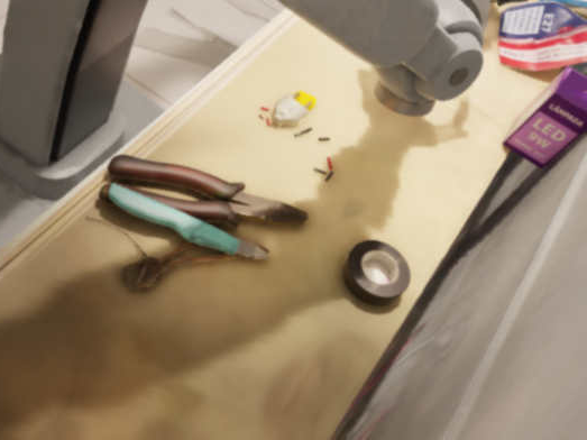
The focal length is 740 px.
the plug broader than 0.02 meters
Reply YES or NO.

YES

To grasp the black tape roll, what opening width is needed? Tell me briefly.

0.065 meters wide.

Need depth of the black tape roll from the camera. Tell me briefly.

Roughly 0.770 meters.

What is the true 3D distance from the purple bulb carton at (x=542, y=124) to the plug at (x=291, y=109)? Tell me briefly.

Approximately 0.295 meters.

